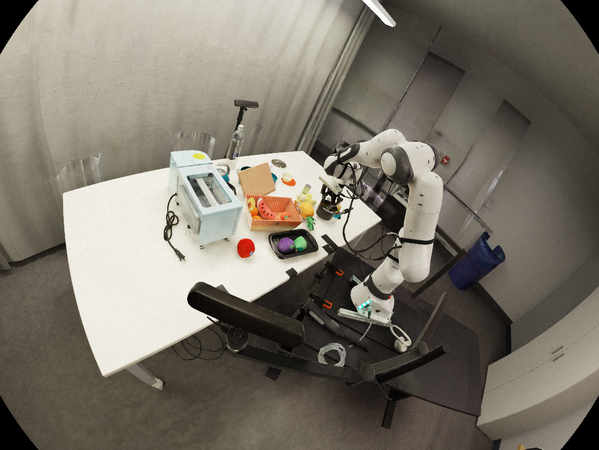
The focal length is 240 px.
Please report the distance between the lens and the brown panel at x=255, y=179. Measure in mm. 1295
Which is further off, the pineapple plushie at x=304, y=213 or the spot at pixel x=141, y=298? pineapple plushie at x=304, y=213
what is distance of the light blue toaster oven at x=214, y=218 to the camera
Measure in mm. 853
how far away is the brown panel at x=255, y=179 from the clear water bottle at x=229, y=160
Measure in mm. 237
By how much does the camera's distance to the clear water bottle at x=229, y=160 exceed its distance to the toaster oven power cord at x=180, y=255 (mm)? 508
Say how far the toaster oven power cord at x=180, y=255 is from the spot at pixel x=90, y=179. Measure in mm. 1062
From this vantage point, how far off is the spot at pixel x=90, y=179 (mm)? 1139
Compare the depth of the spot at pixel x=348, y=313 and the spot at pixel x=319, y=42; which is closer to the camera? spot at pixel x=348, y=313
